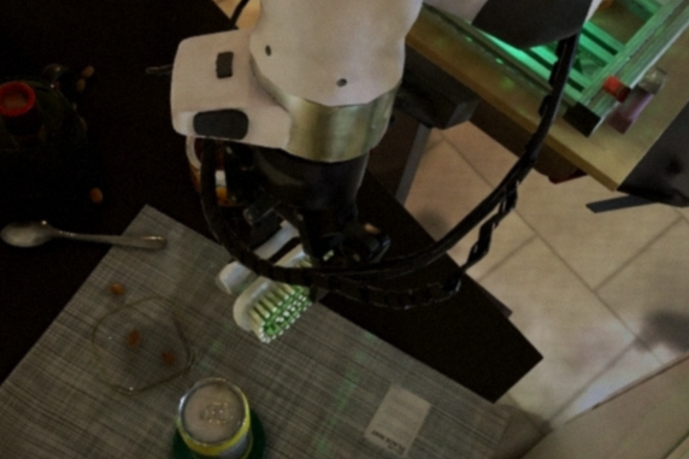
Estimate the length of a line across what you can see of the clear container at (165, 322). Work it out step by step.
True span: about 9.0 cm
Edges: (97, 365), (188, 327)
Span in pixels = sqrt((188 - 97)^2 + (365 - 327)^2) = 99 px
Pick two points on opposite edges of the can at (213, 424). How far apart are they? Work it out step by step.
True span: about 5.6 cm
Edges: (178, 429), (250, 420)
Span in pixels = sqrt((250 - 178)^2 + (429 - 420)^2) = 73 px
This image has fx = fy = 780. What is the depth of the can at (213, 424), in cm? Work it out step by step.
Distance from the camera = focal length * true span / span in pixels = 780 * 5.6 / 73 = 59.8 cm
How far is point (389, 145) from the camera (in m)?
1.261
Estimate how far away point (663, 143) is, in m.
1.123
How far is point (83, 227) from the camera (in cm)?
83.0
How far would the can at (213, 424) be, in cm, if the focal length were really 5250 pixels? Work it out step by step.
Distance from the camera = focal length * true span / span in pixels = 5250 * 5.6 / 73 = 402.7 cm
